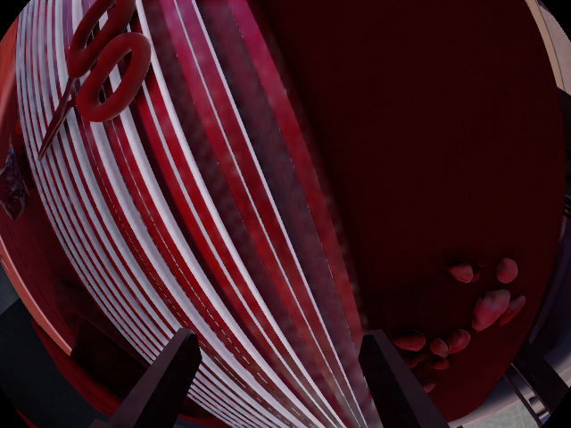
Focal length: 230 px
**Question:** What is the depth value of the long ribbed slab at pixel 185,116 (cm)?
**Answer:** 8.7 cm

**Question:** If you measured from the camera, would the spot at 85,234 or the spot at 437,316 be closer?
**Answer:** the spot at 85,234

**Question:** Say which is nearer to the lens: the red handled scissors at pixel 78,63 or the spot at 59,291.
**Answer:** the red handled scissors at pixel 78,63

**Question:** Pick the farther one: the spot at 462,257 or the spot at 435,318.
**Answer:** the spot at 435,318

